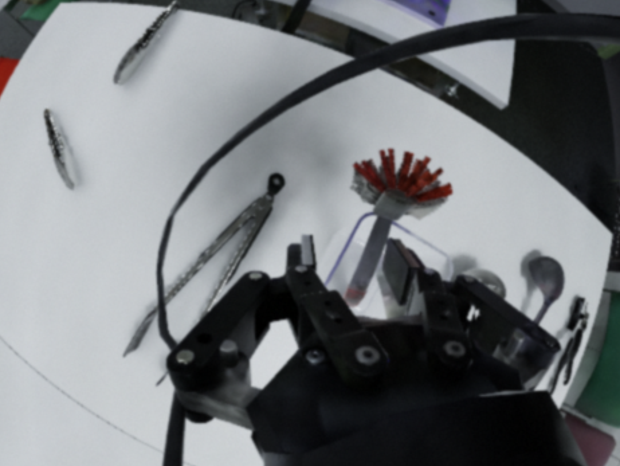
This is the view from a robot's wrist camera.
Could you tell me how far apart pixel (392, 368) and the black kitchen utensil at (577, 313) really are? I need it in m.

0.649

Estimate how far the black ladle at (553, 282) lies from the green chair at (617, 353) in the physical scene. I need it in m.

0.862

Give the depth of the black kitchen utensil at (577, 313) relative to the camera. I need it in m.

0.427

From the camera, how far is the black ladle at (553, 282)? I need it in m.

0.381

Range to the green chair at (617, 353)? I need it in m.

0.620

